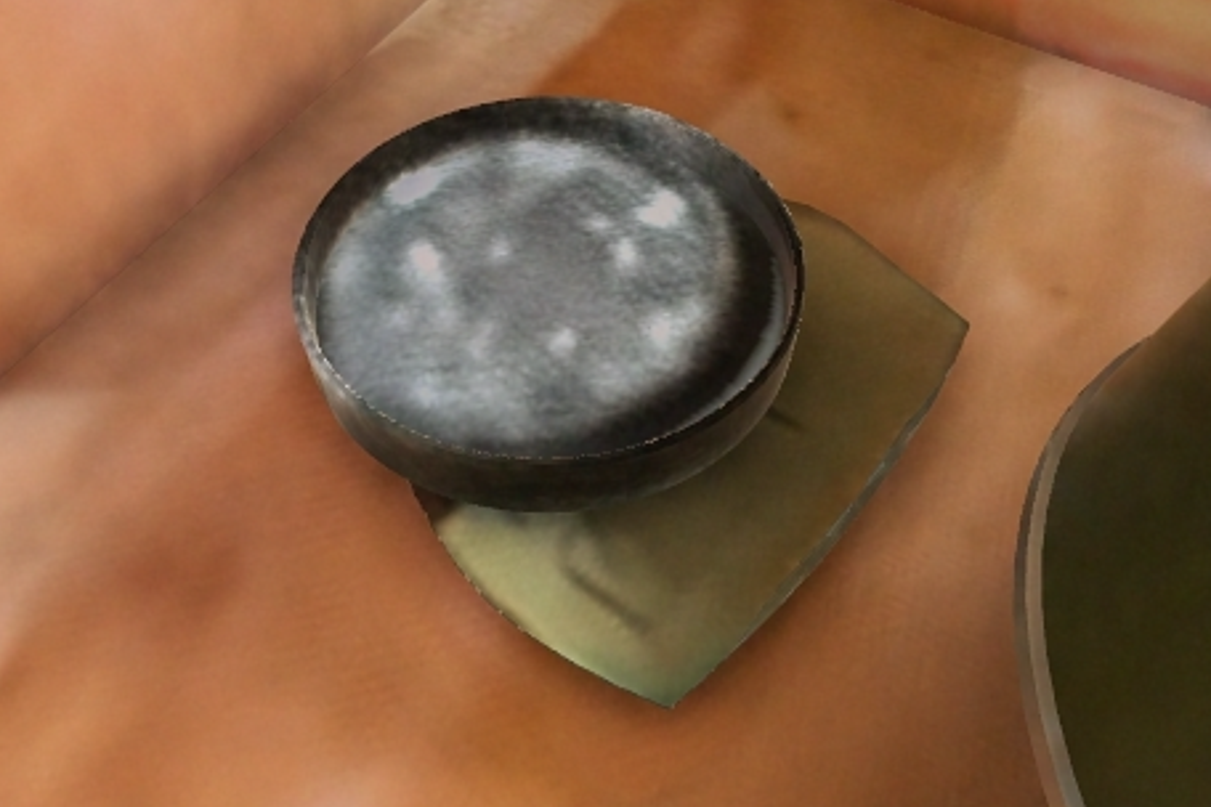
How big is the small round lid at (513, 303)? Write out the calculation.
Real size ~ 9.2 cm
Edges: (292, 303), (804, 303)
Size in pixels = 804 - 292 = 512 px
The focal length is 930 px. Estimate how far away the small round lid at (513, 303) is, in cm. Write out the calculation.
Depth = focal length * real size / size in pixels = 930 * 9.2 / 512 = 16.7 cm
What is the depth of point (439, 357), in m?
0.166
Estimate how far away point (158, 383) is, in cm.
16.7
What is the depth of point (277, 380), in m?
0.170
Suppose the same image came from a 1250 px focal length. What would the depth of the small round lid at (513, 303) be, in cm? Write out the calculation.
Depth = focal length * real size / size in pixels = 1250 * 9.2 / 512 = 22.5 cm
